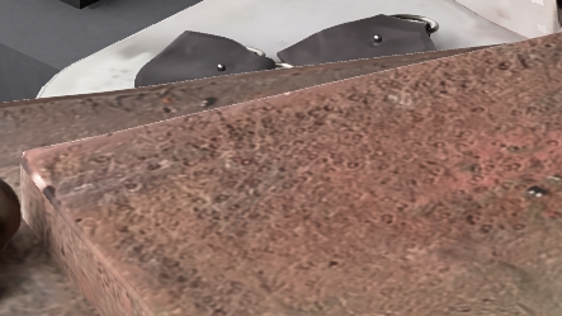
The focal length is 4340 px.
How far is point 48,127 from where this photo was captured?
1573mm

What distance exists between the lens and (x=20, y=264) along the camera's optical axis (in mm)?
1494

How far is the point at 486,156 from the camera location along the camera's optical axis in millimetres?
1497

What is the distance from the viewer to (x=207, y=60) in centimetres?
166.6

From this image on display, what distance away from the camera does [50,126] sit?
157.4 centimetres

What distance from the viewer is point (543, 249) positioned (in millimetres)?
1445

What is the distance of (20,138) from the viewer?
156.7cm

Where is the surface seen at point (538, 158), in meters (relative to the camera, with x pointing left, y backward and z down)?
(-0.089, -1.495, 0.000)

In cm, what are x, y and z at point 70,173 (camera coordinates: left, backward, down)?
(7.3, -149.8, 0.5)

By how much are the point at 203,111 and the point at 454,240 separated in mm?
161

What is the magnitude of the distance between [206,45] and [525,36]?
0.126 meters

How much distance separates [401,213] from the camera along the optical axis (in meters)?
1.468

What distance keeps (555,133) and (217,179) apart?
11.9 centimetres

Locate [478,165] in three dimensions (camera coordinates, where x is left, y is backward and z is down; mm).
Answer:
(-68, -1493, 3)

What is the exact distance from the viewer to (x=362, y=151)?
1.503m
